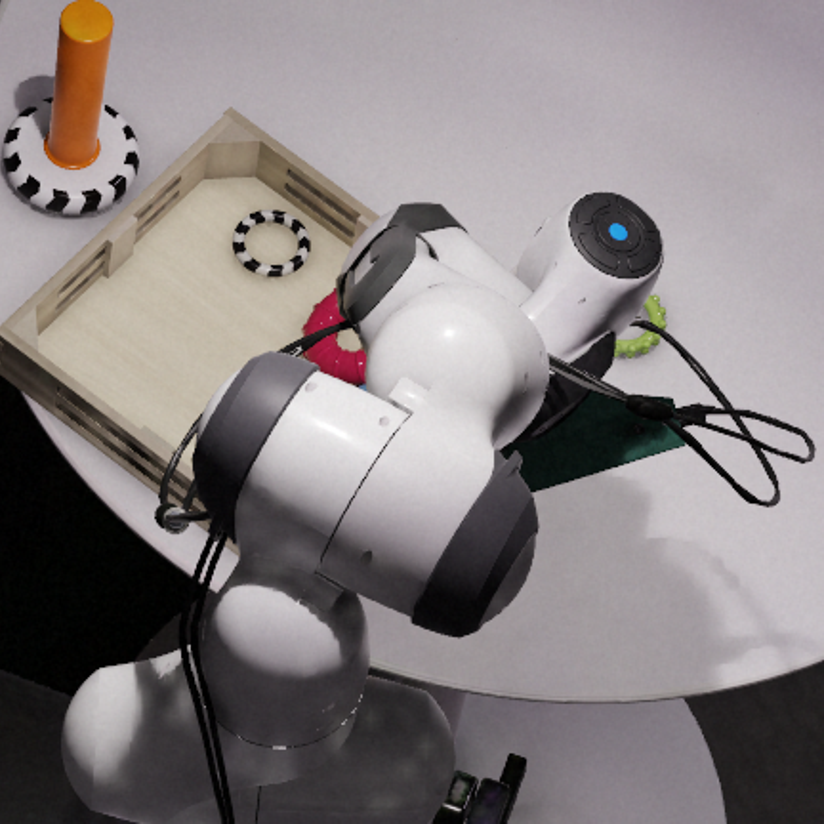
1. Please report the distance between the lens and the orange post. Answer in feet. No need to be exact.
Roughly 15 ft from the viewpoint.
2. the black-and-white ring near x=260, y=267 broader than 0.3 ft
no
3. Can you tell how far the black-and-white ring near x=260, y=267 is from the camera, in feet? No need to be exact.
I'd say 15 ft.
